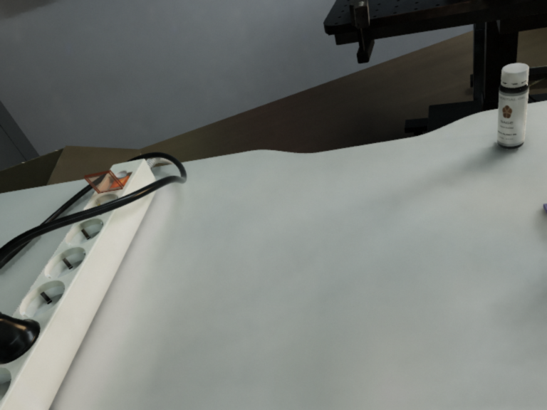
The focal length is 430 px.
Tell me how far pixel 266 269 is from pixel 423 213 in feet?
0.485

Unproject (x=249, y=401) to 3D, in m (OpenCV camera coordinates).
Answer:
(-0.016, 0.131, 0.291)

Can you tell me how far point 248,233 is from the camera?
0.429 meters

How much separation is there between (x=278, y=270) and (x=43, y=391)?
20.2 cm

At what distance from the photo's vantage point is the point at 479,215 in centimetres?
36.4

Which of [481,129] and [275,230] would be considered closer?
[275,230]

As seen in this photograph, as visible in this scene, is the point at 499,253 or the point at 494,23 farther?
the point at 494,23

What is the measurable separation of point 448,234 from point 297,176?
0.594 feet

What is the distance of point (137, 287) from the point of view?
1.347ft

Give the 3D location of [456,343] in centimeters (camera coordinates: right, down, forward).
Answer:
(11.9, 9.0, 28.3)

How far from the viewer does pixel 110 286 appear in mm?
423

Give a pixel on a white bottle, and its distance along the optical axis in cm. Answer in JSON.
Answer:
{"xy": [510, 129], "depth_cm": 40.6}

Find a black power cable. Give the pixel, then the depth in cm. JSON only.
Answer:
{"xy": [7, 248], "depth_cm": 30.4}

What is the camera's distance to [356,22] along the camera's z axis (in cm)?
63.7

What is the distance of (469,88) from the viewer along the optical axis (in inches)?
78.76

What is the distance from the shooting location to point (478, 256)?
0.332 m

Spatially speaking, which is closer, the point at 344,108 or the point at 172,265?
the point at 172,265

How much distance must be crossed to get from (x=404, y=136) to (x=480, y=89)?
0.346 metres

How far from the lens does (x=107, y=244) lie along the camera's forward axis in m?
0.427
